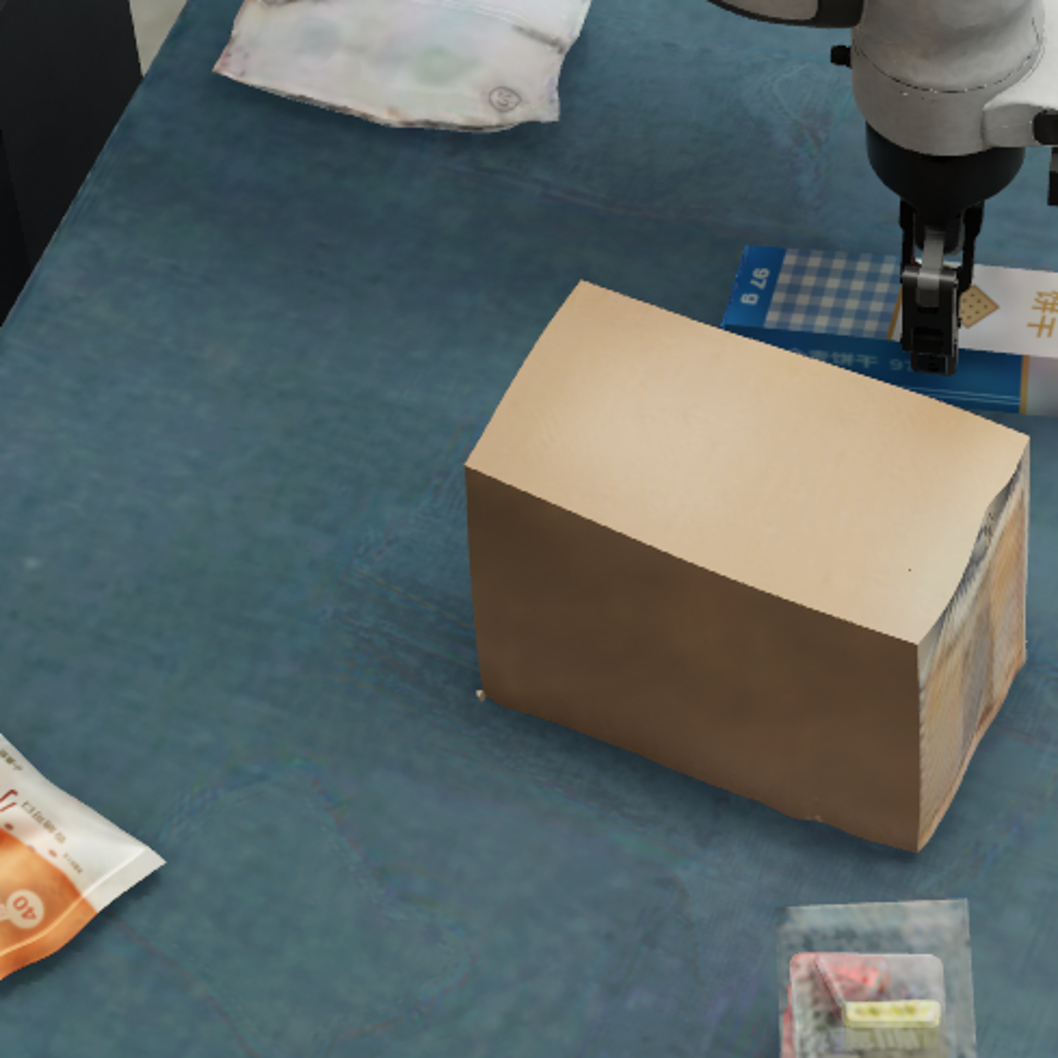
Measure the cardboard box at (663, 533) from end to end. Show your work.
True size ≈ 28.4 cm
Edges: (467, 460), (1020, 667)
Size in pixels = √((1020 - 467)² + (667 - 460)²) = 590 px
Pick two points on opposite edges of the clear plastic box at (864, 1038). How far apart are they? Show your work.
True size ≈ 8.4 cm
Edges: (779, 1039), (975, 1037)
Size in pixels = √((975 - 779)² + (1039 - 1037)²) = 196 px
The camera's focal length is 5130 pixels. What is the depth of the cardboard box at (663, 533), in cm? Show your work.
Depth = focal length × true size / size in pixels = 5130 × 28.4 / 590 = 246.9 cm
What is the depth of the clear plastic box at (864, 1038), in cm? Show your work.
Depth = focal length × true size / size in pixels = 5130 × 8.4 / 196 = 219.9 cm
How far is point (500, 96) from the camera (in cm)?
258.9
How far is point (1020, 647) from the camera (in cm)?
242.4
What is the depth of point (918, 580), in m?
2.27
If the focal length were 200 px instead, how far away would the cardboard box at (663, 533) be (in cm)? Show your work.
Depth = focal length × true size / size in pixels = 200 × 28.4 / 590 = 9.6 cm
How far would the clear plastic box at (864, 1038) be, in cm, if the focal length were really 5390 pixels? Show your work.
Depth = focal length × true size / size in pixels = 5390 × 8.4 / 196 = 231.0 cm
